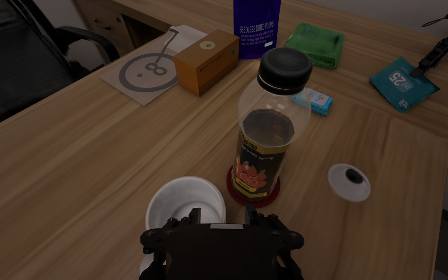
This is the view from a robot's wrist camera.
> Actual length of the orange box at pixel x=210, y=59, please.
About 6.7 inches
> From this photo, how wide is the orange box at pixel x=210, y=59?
About 4.0 inches
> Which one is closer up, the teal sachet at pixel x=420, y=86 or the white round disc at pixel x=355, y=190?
The white round disc
